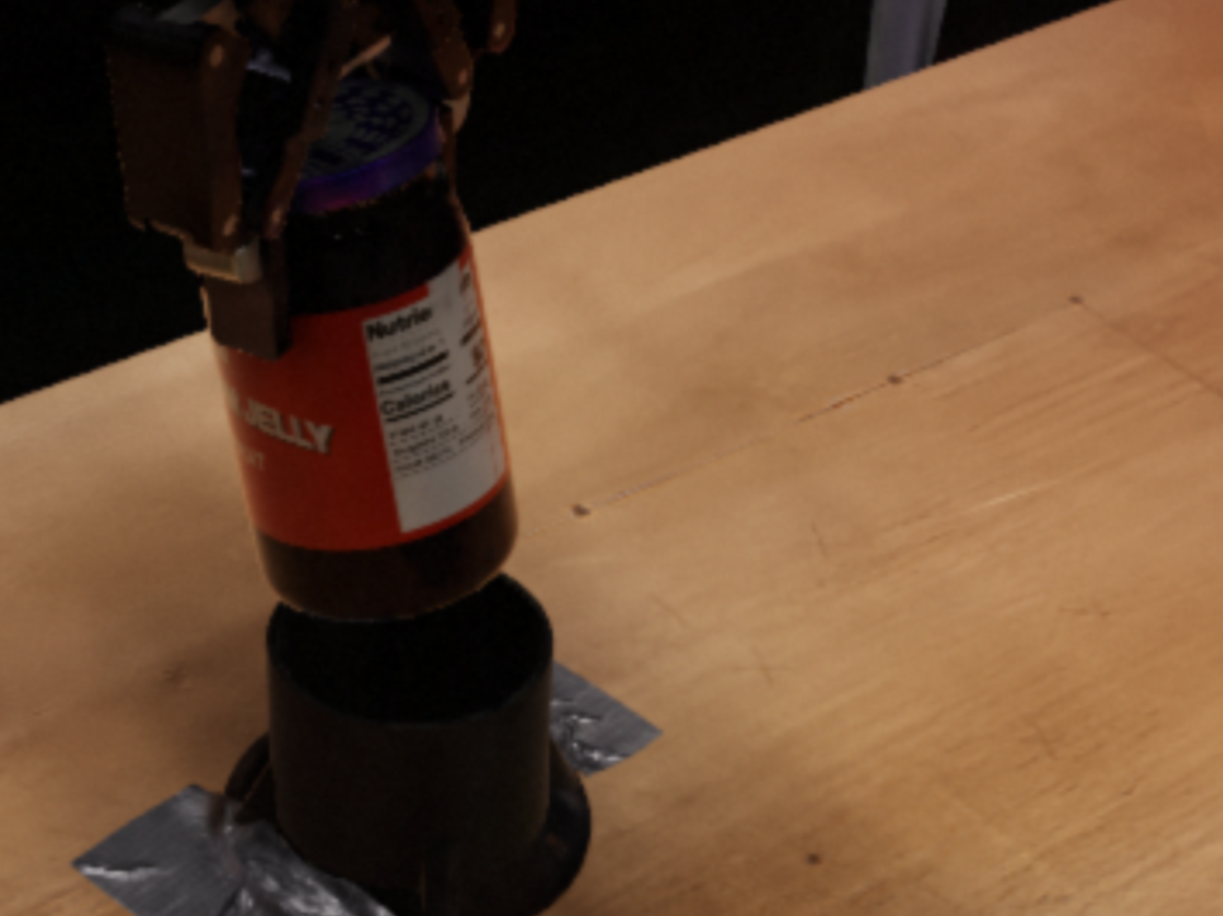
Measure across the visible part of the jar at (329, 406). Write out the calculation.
True span ≈ 7.2 cm
Opposite edges: (228, 427), (496, 373)
Apparent span = √((496 - 228)² + (427 - 373)²) = 273 px
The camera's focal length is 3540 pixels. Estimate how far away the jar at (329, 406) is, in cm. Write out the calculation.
Distance = focal length · true span / apparent span = 3540 · 7.2 / 273 = 93.4 cm
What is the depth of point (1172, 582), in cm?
111.5
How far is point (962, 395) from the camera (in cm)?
119.5
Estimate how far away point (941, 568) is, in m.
1.117
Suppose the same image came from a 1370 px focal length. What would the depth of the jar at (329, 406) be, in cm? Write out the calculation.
Distance = focal length · true span / apparent span = 1370 · 7.2 / 273 = 36.1 cm
